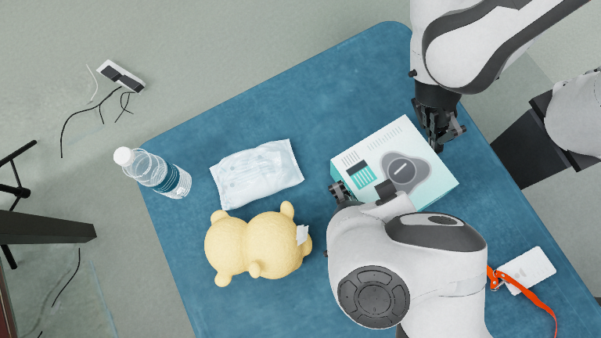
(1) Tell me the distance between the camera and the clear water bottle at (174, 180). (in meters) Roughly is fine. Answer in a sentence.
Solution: The camera is 0.79 m from the clear water bottle at (174, 180).
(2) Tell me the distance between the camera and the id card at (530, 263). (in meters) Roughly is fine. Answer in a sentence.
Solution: The camera is 0.75 m from the id card at (530, 263).
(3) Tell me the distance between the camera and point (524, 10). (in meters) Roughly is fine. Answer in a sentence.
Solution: The camera is 0.37 m from point (524, 10).
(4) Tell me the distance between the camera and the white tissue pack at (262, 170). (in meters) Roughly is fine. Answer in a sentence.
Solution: The camera is 0.79 m from the white tissue pack at (262, 170).
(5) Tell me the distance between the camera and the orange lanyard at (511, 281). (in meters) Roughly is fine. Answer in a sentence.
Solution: The camera is 0.73 m from the orange lanyard at (511, 281).
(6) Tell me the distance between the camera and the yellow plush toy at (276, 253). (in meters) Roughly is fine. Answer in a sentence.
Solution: The camera is 0.70 m from the yellow plush toy at (276, 253).
